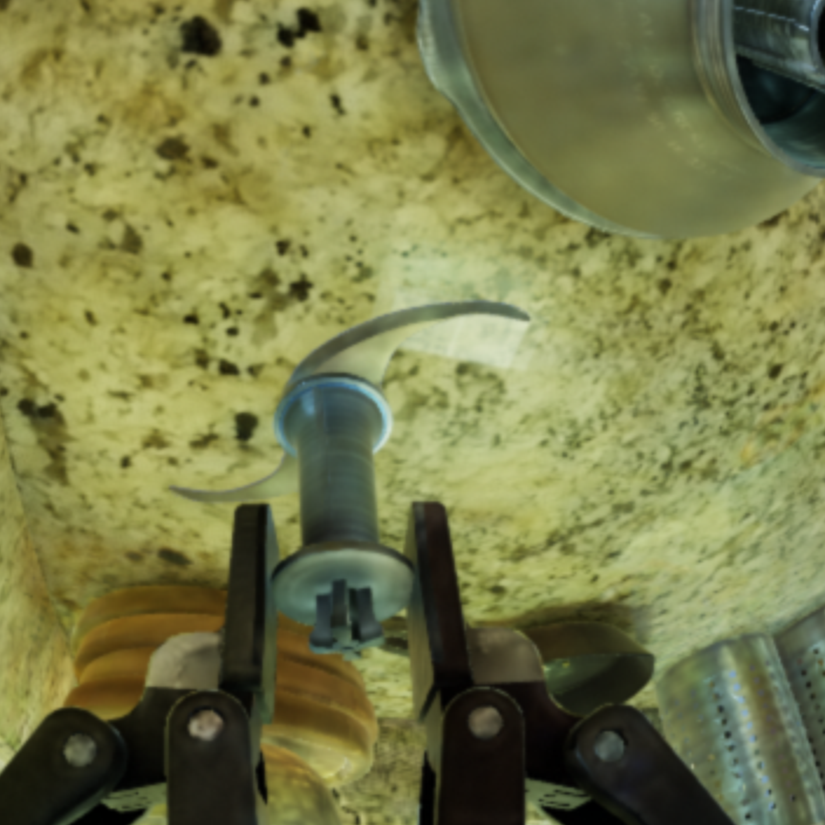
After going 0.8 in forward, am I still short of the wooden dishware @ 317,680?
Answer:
yes
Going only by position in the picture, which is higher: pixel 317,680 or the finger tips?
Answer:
the finger tips
